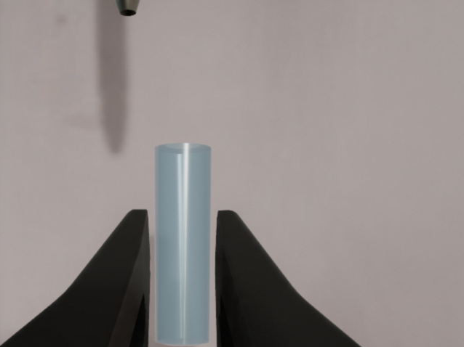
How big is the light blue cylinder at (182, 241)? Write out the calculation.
Physical size ≈ 3.3 cm
Endpoints: (182, 142), (182, 346)
Size in pixels = 346 - 142 = 204 px
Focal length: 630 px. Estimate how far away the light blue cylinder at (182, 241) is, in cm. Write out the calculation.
Depth = focal length * physical size / size in pixels = 630 * 3.3 / 204 = 10.2 cm
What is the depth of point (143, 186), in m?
0.179
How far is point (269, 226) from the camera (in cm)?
17.8
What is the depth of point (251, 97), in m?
0.181
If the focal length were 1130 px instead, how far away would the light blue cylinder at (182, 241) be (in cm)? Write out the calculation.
Depth = focal length * physical size / size in pixels = 1130 * 3.3 / 204 = 18.3 cm
